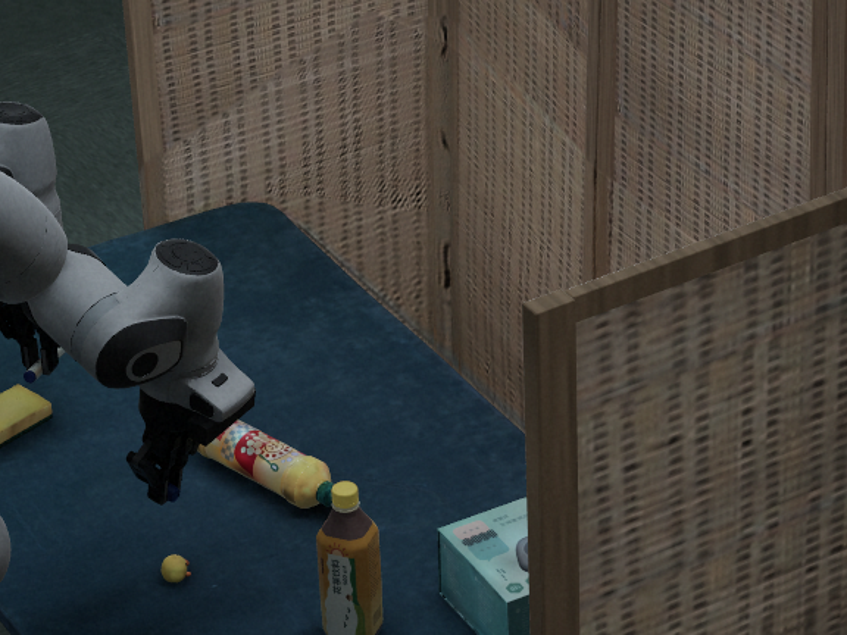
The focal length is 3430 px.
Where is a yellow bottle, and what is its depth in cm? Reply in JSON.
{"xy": [284, 476], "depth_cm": 404.3}
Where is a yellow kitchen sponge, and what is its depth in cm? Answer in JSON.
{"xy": [27, 413], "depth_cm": 422.1}
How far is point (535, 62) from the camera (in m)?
4.457
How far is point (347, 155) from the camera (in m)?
4.750
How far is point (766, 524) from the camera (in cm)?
285.1
